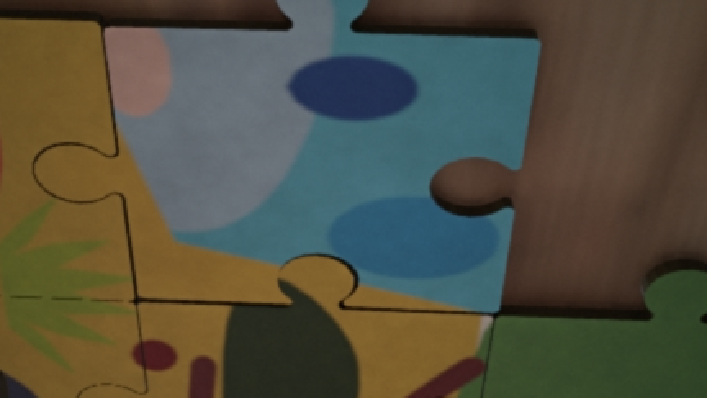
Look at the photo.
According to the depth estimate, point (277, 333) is 7 inches from the camera.
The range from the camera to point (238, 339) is 7 inches.
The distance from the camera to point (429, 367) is 7 inches.
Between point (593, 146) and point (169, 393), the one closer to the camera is point (593, 146).
